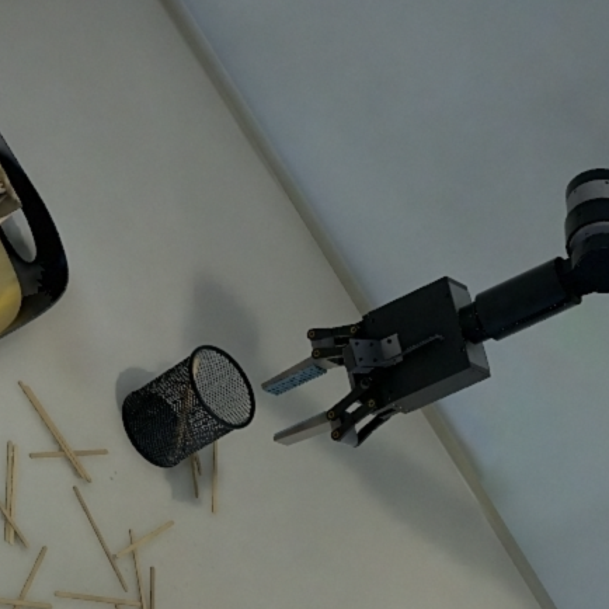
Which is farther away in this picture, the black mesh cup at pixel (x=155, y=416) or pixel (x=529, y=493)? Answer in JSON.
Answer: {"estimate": "pixel (x=529, y=493)"}
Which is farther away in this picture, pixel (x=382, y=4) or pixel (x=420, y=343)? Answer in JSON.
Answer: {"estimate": "pixel (x=382, y=4)"}
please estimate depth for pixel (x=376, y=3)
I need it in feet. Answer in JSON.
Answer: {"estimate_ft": 8.4}
